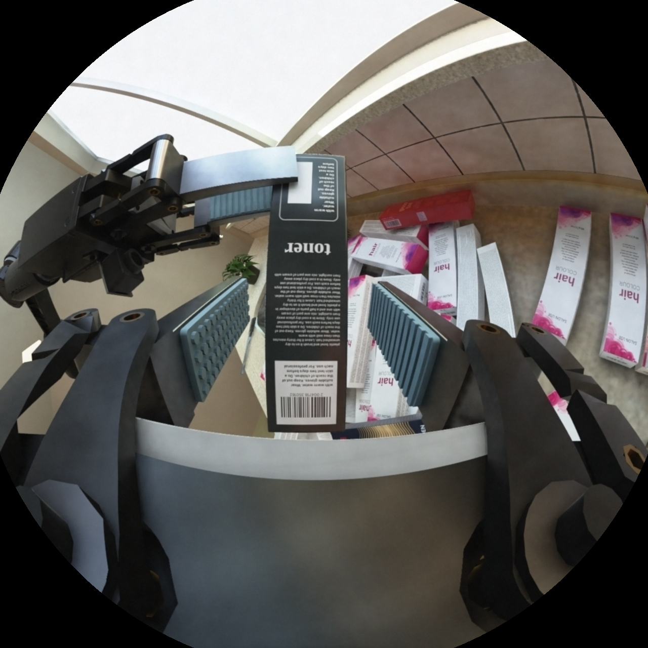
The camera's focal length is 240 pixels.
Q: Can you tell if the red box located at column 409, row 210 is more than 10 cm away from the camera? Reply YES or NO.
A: YES
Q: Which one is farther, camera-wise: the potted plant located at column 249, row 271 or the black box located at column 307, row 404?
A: the potted plant
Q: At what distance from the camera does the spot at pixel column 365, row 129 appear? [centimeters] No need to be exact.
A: It's about 28 cm away.
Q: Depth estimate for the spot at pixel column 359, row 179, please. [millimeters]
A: Roughly 438 mm from the viewpoint.
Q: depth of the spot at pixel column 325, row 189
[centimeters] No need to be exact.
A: It's about 11 cm away.
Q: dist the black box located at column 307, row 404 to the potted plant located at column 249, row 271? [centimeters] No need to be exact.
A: roughly 111 cm
